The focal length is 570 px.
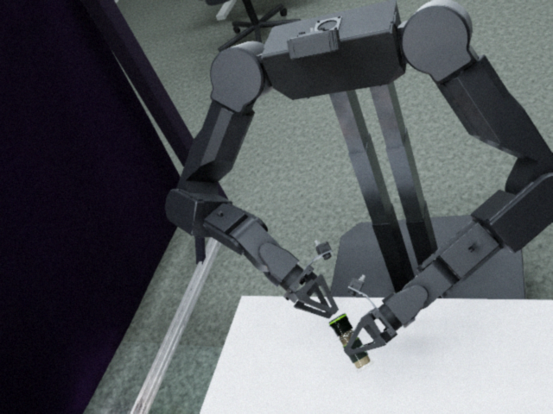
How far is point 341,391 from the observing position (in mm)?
1273

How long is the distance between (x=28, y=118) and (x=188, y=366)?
1.082 meters

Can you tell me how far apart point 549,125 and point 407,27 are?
1.717 m

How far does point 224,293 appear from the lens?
243.4 cm

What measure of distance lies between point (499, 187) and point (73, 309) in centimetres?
171.0

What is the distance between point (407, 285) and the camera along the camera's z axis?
1127 millimetres

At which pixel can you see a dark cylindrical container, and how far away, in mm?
(340, 322), 1138 mm

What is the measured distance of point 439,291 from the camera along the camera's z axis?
1.118 metres

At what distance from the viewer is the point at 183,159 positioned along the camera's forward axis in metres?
2.510

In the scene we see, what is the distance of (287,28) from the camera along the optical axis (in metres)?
1.174

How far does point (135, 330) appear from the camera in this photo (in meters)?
2.462

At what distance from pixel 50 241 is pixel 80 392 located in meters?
0.578

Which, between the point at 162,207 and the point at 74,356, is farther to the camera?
the point at 162,207

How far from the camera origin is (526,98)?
8.642 ft

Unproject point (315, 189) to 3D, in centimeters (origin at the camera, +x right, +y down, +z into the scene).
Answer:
(18.5, -8.3, 270.0)

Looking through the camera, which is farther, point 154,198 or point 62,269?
point 154,198

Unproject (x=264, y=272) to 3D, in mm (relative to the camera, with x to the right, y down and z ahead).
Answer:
(-25, 137, 1208)

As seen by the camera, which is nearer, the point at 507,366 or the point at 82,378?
the point at 507,366
